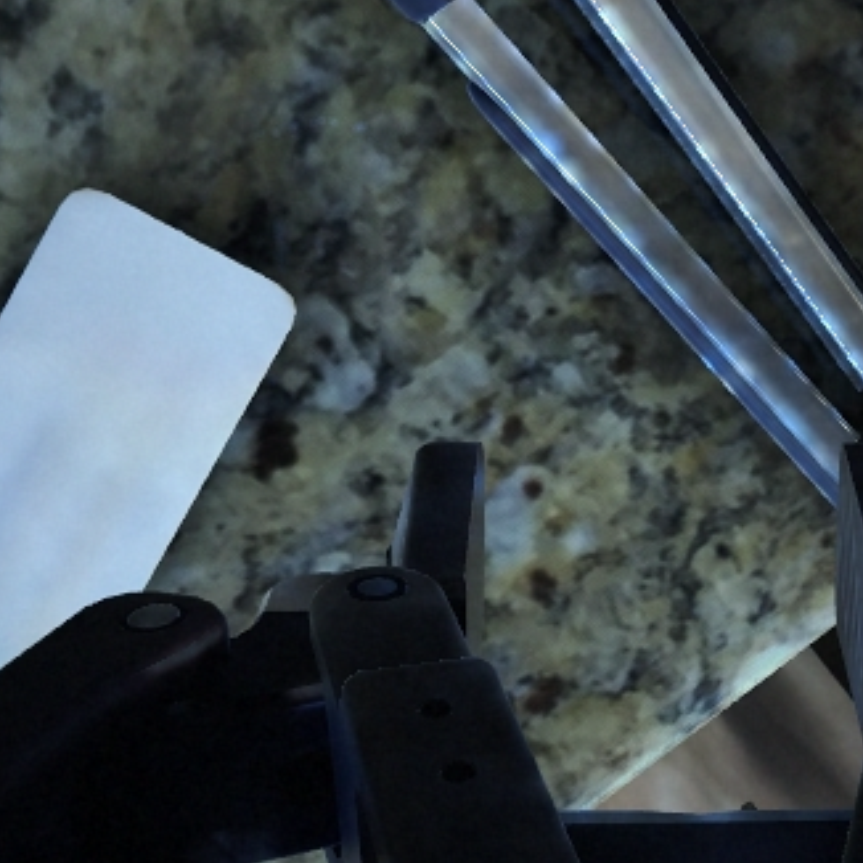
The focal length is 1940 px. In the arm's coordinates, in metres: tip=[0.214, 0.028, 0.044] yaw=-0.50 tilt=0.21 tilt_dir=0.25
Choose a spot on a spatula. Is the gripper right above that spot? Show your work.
Spatula: pixel (141, 398)
Going straight down, the gripper lands at: (523, 337)
Gap right in the image ≈ -0.064 m
Gap up in the image ≈ -0.008 m
Image right, in the arm's axes = (cos(yaw), sin(yaw)) = (cos(-0.50), sin(-0.50)) = (0.878, -0.479)
Image up, in the arm's axes = (-sin(yaw), cos(yaw)) = (0.479, 0.878)
Move = gap right · image right + gap up · image up = -0.064 · (0.878, -0.479) + (-0.008) · (0.479, 0.878) = (-0.060, 0.024) m
New position = tip + move = (0.214, 0.028) + (-0.060, 0.024) = (0.154, 0.052) m
Length of the move = √((-0.060)² + 0.024²) = 0.065 m
Lined up (within 0.02 m)? 0.065 ≥ 0.02, so no
